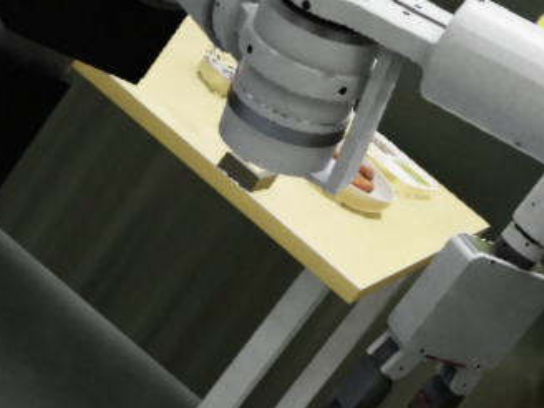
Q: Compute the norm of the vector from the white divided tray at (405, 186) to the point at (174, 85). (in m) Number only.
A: 0.5
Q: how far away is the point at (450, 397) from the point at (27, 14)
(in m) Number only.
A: 0.6
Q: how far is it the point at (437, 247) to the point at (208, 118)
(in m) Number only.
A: 0.4
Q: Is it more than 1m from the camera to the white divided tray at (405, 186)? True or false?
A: True.
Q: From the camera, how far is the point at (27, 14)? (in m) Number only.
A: 1.4
